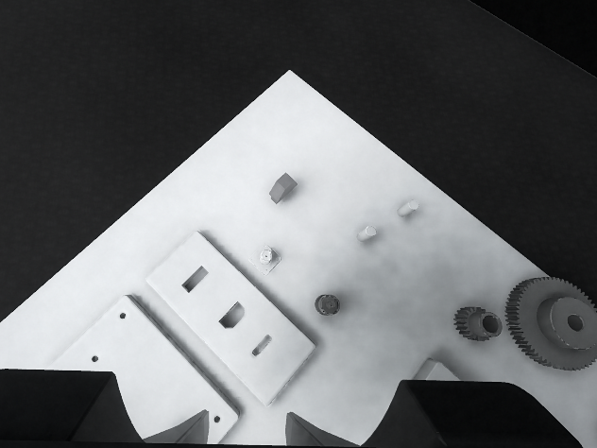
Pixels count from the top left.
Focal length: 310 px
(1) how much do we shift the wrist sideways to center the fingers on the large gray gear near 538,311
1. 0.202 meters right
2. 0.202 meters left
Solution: 1
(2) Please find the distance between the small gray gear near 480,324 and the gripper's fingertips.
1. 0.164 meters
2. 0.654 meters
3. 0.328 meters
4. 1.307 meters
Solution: 1
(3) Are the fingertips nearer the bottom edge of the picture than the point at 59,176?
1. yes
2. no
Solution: 1
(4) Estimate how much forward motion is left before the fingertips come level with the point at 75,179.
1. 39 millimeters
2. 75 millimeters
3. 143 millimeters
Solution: 3
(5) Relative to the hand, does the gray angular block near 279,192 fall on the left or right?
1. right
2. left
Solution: 1
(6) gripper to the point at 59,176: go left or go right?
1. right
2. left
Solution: 2
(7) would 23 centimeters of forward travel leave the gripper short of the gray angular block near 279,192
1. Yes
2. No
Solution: 2
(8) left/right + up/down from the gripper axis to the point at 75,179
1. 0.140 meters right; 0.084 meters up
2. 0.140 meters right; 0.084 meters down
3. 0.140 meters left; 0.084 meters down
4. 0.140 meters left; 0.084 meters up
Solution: 4
